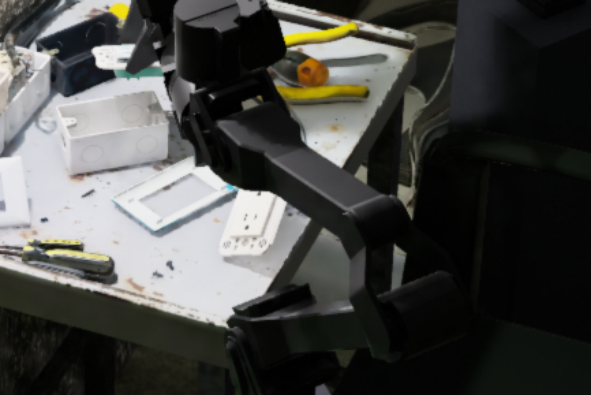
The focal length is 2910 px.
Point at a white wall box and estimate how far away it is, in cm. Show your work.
Position in the image: (122, 120)
Opposite edges: (57, 141), (167, 123)
Apparent span = sqrt((167 - 57)^2 + (141 - 123)^2) = 111 px
Real span: about 11.8 cm
Distance from the camera = focal length * real span / apparent span = 2910 * 11.8 / 111 = 309.4 cm
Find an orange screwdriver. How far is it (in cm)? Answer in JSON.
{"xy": [296, 63], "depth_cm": 308.2}
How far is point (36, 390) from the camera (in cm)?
340.3
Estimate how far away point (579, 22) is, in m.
3.200
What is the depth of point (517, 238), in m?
3.331
